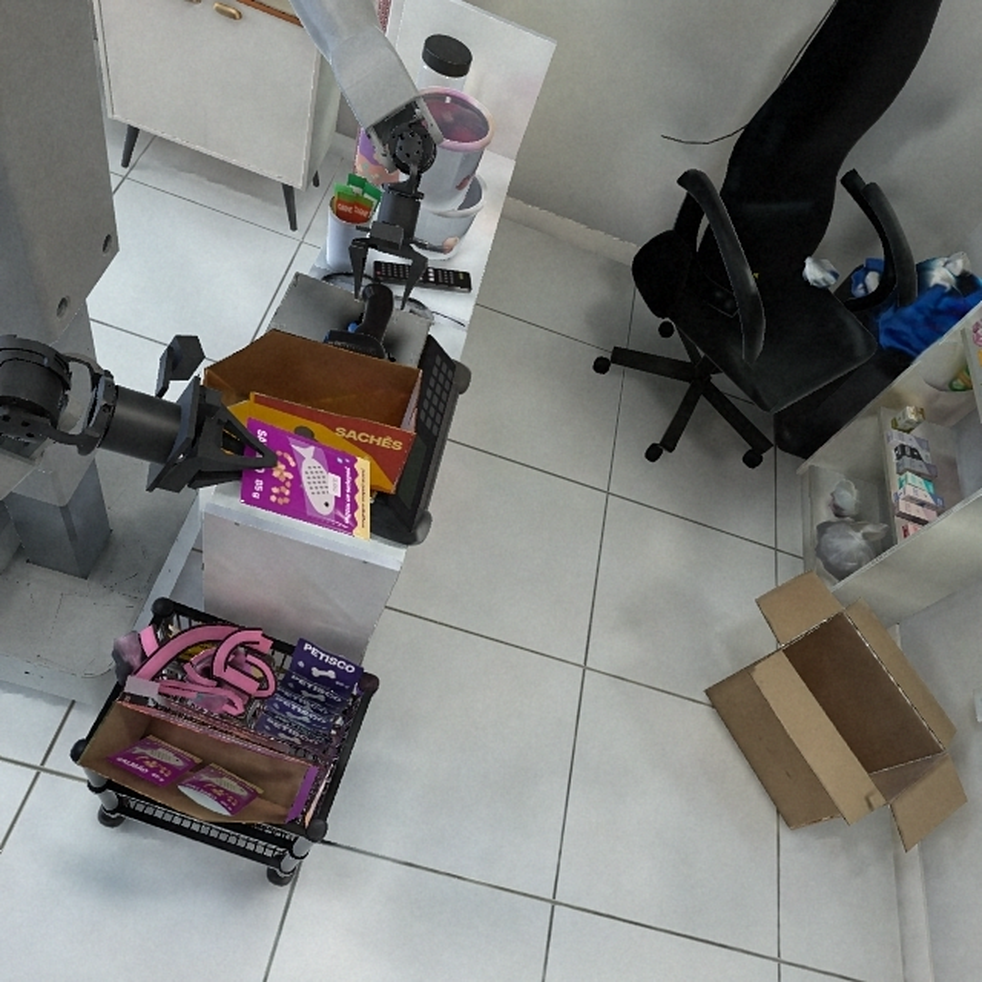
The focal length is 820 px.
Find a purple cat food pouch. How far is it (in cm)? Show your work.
Position in the image: (229, 798)
Edges: (191, 775), (246, 805)
Size in pixels = √((246 − 191)² + (805 − 775)²) = 63 px
Actual size ≈ 9.4 cm
Distance = focal length × actual size / size in pixels = 820 × 9.4 / 63 = 122.3 cm
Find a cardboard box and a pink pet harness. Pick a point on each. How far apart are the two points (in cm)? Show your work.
Cardboard box: at (278, 771), depth ≈ 132.5 cm
Pink pet harness: at (233, 677), depth ≈ 127.9 cm
Gap across the image ≈ 17.2 cm
Depth gap = 132.5 − 127.9 = 4.6 cm
Total distance = √(gap across the image² + depth gap²) = √(17.2² + 4.6²) = 17.8 cm
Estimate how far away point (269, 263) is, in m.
2.565
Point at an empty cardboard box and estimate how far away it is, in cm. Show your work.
Position in the image: (863, 723)
Edges: (779, 645), (917, 842)
Size in pixels = √((917 − 779)² + (842 − 645)²) = 241 px
Actual size ≈ 62.3 cm
Distance = focal length × actual size / size in pixels = 820 × 62.3 / 241 = 212.0 cm
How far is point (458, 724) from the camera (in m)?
1.991
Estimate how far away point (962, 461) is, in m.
2.362
